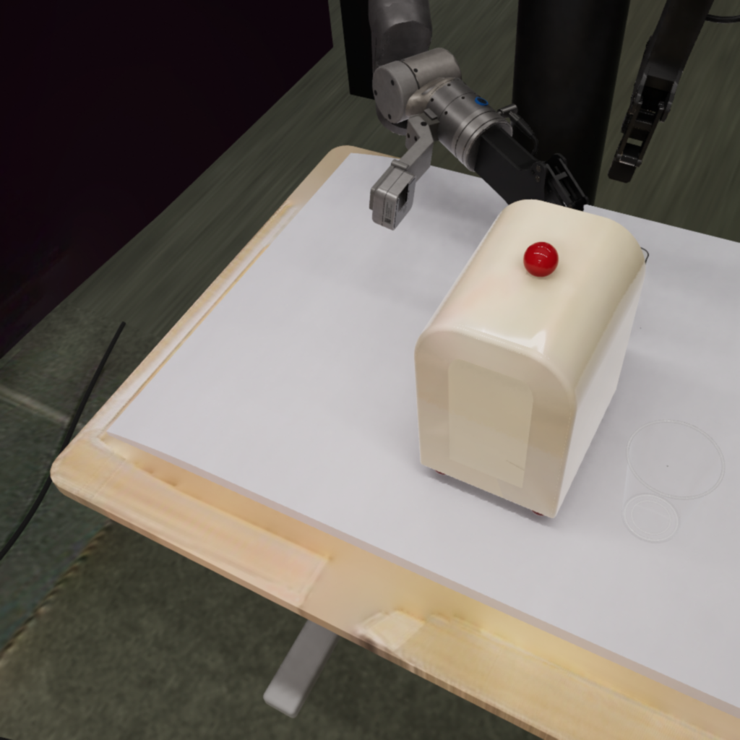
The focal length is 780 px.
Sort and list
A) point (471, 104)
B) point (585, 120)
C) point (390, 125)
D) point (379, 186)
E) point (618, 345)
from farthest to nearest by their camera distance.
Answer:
point (585, 120) > point (390, 125) > point (471, 104) > point (379, 186) > point (618, 345)

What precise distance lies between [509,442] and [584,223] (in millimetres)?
175

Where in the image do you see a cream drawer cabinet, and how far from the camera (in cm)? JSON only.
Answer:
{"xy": [491, 368], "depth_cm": 54.0}

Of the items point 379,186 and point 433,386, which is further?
point 379,186

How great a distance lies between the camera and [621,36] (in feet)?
3.056

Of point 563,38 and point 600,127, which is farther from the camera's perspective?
point 600,127

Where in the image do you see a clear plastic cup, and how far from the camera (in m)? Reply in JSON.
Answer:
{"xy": [682, 457], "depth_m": 0.632}

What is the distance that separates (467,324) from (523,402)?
0.234ft

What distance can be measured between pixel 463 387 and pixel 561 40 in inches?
21.30

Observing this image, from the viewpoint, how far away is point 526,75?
0.970 m

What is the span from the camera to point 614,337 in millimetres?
577

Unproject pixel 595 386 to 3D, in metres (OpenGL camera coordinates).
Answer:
(0.167, -0.012, -0.578)

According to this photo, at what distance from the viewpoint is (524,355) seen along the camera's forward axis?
1.683ft

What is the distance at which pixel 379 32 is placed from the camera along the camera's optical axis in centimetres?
82.0

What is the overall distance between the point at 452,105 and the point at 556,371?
0.352 metres

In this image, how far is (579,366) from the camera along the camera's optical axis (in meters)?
0.525

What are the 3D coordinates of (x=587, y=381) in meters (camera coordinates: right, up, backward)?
(0.150, -0.008, -0.538)

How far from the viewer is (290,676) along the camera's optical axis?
124.7cm

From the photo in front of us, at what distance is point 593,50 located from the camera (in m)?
0.916
